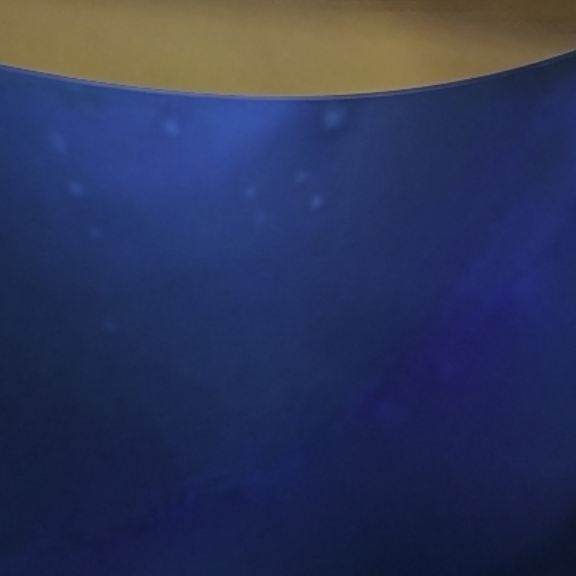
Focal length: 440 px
<question>the surface at [522, 227] or the surface at [252, 436] nearer to camera
Reply in plain English.</question>
<answer>The surface at [522, 227] is nearer the lens.</answer>
<question>At what distance from the camera does the surface at [207, 463] appear? A rough figure will do. Reply in plain English.</question>
<answer>9 cm, roughly.</answer>
<question>How far from the camera would you say the surface at [255, 360] is? A rough figure will do. Reply in plain English.</question>
<answer>That's 9 cm.</answer>
